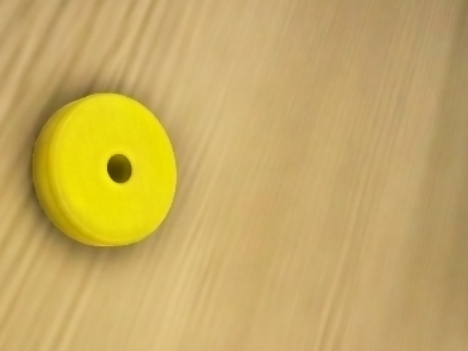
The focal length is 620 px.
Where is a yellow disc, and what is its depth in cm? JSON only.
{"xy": [90, 190], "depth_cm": 14.5}
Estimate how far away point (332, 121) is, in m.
0.22
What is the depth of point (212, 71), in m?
0.19
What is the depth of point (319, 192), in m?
0.22
